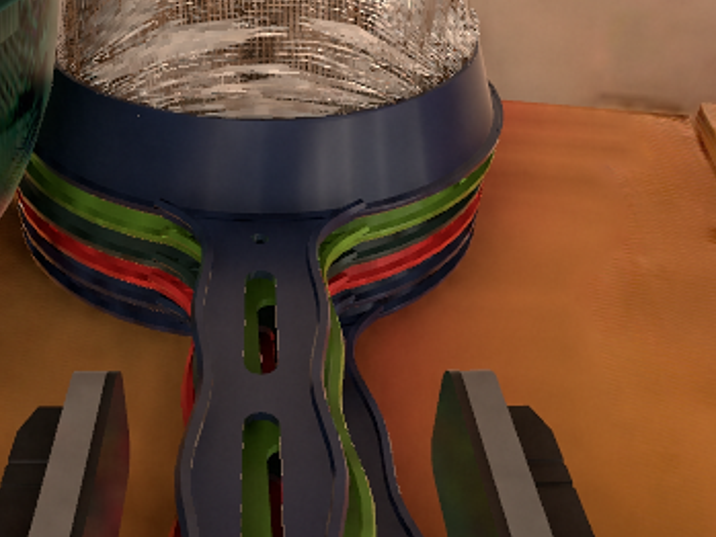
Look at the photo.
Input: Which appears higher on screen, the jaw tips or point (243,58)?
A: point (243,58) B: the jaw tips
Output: A
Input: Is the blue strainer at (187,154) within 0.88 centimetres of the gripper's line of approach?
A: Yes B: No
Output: B
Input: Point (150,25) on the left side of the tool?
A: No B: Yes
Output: B
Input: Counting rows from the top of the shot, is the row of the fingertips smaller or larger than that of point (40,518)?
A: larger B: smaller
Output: B
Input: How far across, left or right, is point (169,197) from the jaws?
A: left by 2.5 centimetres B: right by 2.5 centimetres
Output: A
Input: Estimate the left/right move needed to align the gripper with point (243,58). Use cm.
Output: Left by 0.7 centimetres
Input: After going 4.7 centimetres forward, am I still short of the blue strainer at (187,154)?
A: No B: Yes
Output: B
